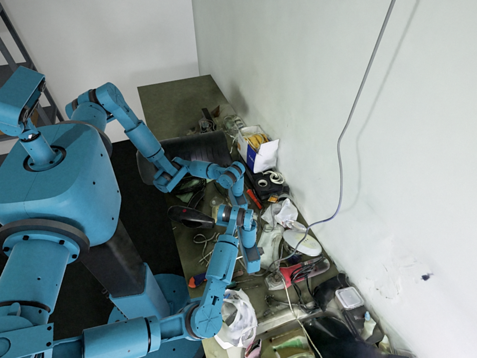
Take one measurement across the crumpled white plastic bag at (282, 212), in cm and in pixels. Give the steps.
Physical span ≈ 12.0 cm
Edges: (272, 215), (297, 210)
Span in the image = √((297 - 272)² + (215 - 210)²) = 25 px
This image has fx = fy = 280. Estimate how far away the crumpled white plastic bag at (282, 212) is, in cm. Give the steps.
Distance from the camera = focal length · physical span / span in the image = 280 · 12.0 / 25 = 134.4 cm
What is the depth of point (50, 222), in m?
0.560
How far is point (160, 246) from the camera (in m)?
2.200
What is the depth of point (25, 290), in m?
0.497
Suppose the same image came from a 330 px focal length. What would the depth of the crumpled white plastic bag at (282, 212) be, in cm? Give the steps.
Distance from the camera = focal length · physical span / span in the image = 330 · 12.0 / 25 = 158.4 cm
